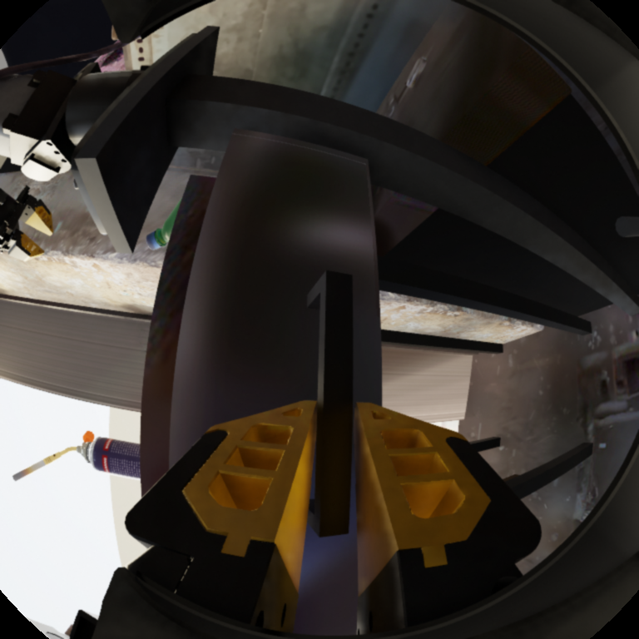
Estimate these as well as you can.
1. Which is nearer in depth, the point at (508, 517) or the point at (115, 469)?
The point at (508, 517) is nearer.
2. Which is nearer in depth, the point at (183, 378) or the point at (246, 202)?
The point at (183, 378) is nearer.
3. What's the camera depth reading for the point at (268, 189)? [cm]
13.2 cm or so.
